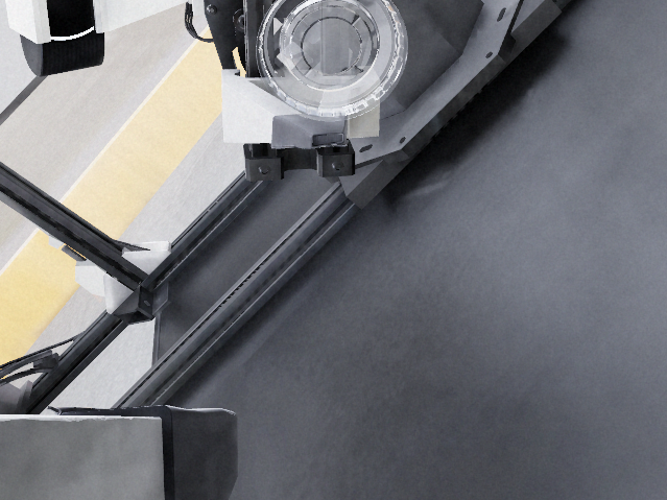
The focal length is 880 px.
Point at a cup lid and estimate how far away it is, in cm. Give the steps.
Pixel: (348, 73)
Opposite edges: (256, 58), (407, 41)
Apparent size = sqrt((407 - 256)^2 + (58 - 41)^2) = 152 px
Actual size: about 4.7 cm
Depth = focal length * actual size / apparent size = 880 * 4.7 / 152 = 27.2 cm
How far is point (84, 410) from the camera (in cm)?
9.7
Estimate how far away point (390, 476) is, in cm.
41.5
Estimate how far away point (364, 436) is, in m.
0.45
